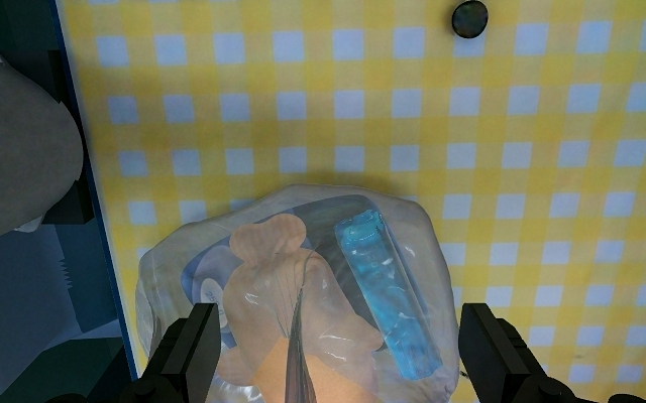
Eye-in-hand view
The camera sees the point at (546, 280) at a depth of 48 cm.
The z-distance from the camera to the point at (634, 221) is 45 cm.
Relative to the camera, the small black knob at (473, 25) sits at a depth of 37 cm.
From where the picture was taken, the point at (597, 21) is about 39 cm away.
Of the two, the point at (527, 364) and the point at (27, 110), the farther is the point at (27, 110).
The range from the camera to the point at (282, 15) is 39 cm.
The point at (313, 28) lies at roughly 40 cm from the camera.
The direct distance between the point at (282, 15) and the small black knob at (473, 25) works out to 17 cm.
